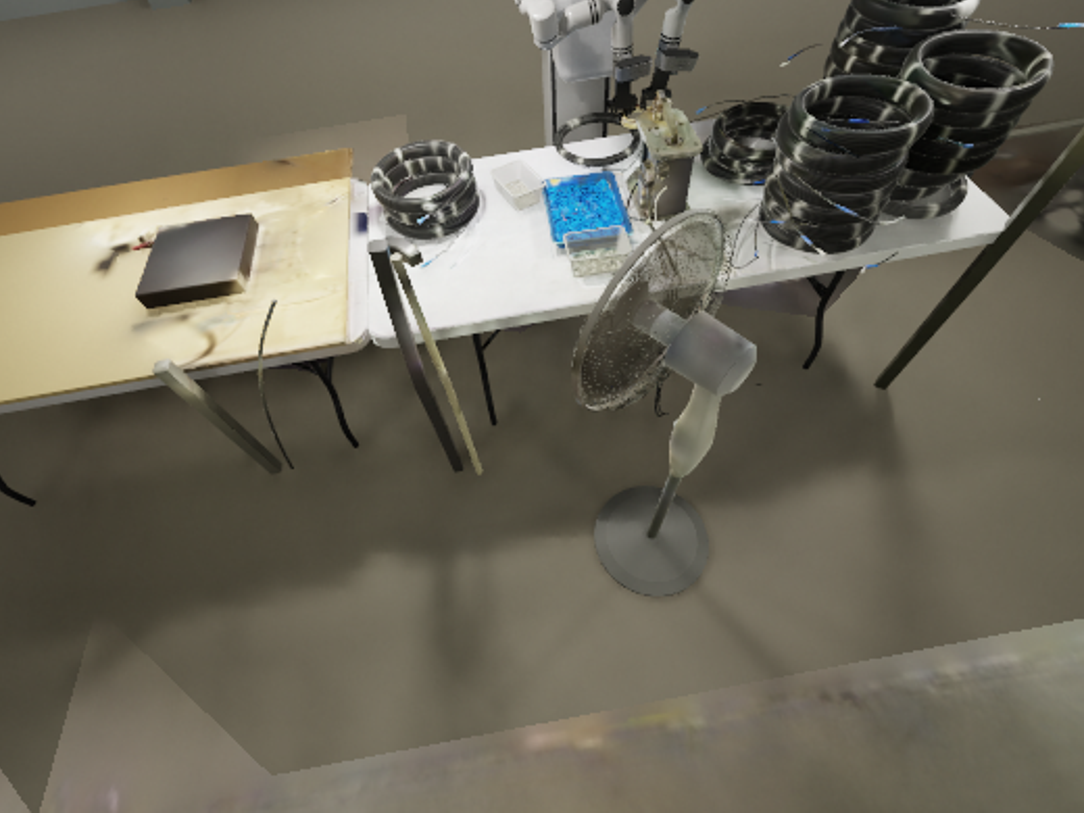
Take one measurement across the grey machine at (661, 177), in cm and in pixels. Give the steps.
Real span ≈ 31.3 cm
Edges: (654, 221), (673, 108)
Span in pixels = sqrt((673 - 654)^2 + (221 - 108)^2) = 115 px
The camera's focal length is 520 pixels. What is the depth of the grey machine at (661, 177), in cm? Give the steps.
Distance = focal length * real span / span in pixels = 520 * 31.3 / 115 = 141.5 cm
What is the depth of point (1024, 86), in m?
1.19
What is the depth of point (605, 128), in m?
2.00
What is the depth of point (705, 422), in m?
1.07
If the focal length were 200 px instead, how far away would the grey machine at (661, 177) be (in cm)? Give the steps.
Distance = focal length * real span / span in pixels = 200 * 31.3 / 115 = 54.4 cm
